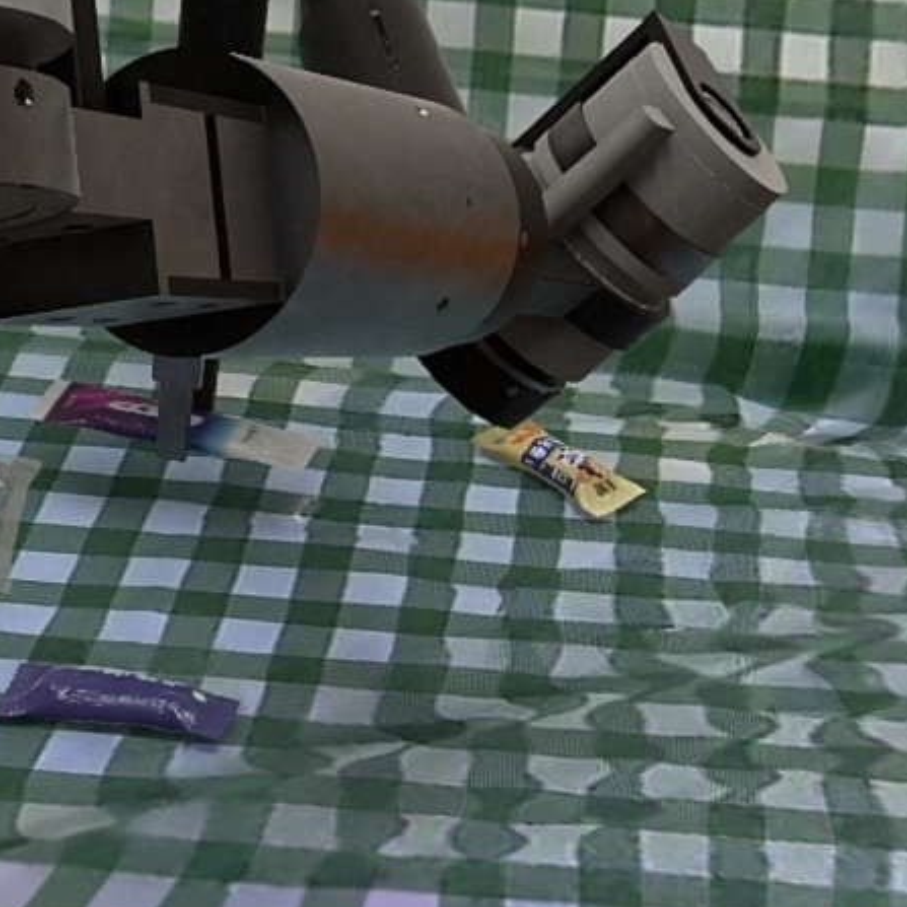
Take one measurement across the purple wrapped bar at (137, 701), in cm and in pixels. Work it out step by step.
Real size: about 11.0 cm
Endpoints: (6, 688), (237, 712)
Apparent size = sqrt((237 - 6)^2 + (712 - 688)^2) = 232 px
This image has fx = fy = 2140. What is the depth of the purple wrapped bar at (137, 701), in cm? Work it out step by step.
Distance from the camera = focal length * real size / apparent size = 2140 * 11.0 / 232 = 101.5 cm
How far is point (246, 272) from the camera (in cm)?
56.0
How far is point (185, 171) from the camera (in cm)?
53.9
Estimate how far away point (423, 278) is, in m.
0.639
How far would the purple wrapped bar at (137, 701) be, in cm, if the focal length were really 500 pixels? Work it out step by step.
Distance from the camera = focal length * real size / apparent size = 500 * 11.0 / 232 = 23.7 cm
